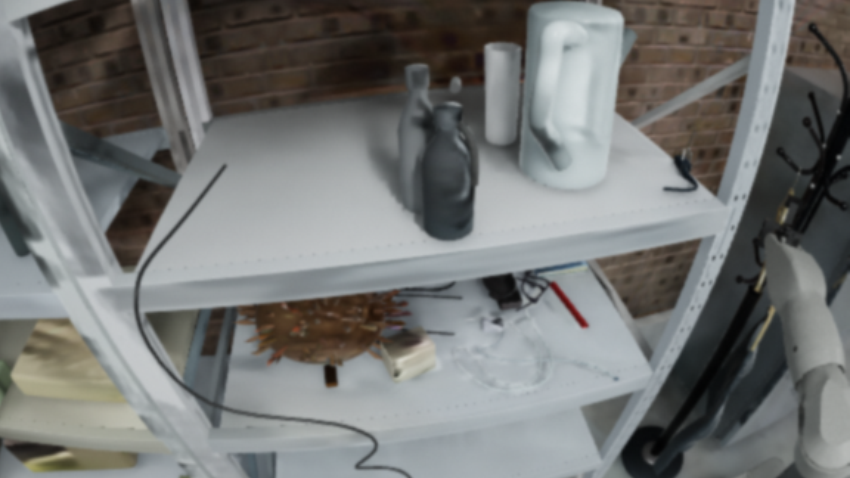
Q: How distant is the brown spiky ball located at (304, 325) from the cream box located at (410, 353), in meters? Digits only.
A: 0.215
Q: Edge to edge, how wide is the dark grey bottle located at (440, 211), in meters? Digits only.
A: 0.071
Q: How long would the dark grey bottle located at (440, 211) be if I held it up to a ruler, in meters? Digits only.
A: 0.175
